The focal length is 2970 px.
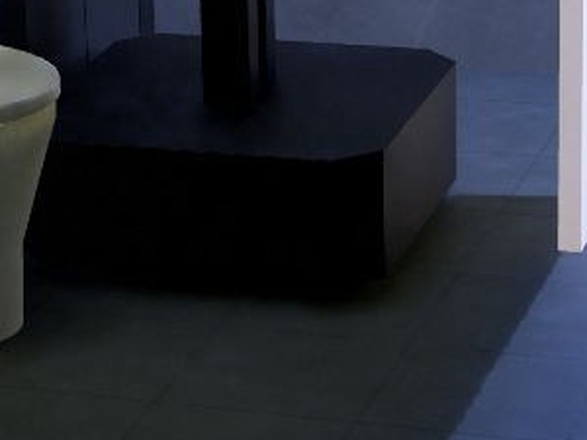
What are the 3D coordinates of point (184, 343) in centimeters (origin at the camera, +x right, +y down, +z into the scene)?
(-16.4, 18.6, 447.9)

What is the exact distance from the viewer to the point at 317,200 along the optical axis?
452.5cm

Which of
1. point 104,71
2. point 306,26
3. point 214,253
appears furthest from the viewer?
point 306,26

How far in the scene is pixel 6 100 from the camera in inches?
170.14

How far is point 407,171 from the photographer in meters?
4.70

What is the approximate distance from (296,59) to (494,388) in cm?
91.7

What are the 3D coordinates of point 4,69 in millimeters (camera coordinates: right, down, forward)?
(-435, -227, 4462)

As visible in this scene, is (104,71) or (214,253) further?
(104,71)

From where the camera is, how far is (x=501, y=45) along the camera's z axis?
574.0cm

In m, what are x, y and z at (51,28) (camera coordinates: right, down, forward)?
(-0.406, -0.322, 4.970)

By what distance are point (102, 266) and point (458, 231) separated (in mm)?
625

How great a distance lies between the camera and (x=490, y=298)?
4627 millimetres

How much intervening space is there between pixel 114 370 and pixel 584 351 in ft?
2.28

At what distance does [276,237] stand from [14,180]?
435mm

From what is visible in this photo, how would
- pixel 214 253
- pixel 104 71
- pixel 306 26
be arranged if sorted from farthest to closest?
pixel 306 26 → pixel 104 71 → pixel 214 253

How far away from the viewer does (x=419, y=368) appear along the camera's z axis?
436.7 cm

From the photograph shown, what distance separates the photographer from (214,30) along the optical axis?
4.73 metres

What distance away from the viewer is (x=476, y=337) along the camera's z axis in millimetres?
4477

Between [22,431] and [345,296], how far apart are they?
26.81 inches

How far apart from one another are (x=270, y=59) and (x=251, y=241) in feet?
1.31

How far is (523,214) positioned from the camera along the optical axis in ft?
16.36
